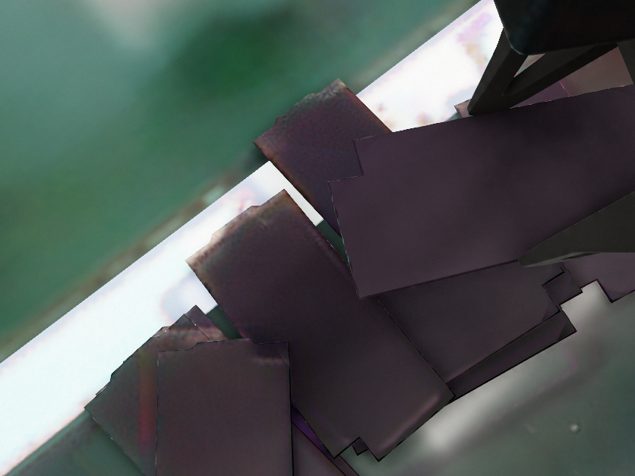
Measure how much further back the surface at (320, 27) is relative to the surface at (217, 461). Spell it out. Ten centimetres.
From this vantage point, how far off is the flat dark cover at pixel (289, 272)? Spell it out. Thirty centimetres.
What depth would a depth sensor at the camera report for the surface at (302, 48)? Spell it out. Thirty-six centimetres.
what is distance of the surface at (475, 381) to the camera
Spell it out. Twenty-eight centimetres.
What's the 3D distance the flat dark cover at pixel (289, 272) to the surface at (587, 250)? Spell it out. Sixteen centimetres.
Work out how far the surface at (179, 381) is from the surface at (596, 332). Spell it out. Twenty-one centimetres.
